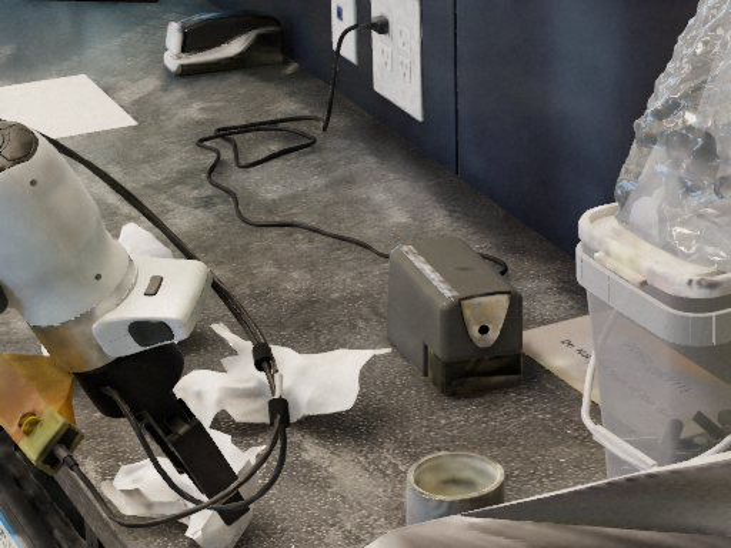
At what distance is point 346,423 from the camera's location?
7.142ft

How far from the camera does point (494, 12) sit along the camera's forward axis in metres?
2.578

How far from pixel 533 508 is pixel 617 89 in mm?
1052

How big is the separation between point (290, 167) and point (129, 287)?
1.127 m

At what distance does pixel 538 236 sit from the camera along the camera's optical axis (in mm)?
2576

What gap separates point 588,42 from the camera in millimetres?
2395

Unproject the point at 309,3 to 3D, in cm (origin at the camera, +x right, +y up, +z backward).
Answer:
(-7.3, 35.0, -306.8)

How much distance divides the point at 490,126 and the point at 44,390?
105.5cm

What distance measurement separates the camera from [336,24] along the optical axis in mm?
2987

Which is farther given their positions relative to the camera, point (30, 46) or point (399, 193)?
point (30, 46)

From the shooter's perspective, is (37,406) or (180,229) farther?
(180,229)

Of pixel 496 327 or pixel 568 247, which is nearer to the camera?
pixel 496 327

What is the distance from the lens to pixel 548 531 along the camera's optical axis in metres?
1.367

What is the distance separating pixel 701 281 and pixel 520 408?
403mm

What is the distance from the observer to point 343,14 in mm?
2961

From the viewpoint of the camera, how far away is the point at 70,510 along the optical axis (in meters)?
2.668

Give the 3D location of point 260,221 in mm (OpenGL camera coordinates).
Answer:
(-116, 58, -2616)
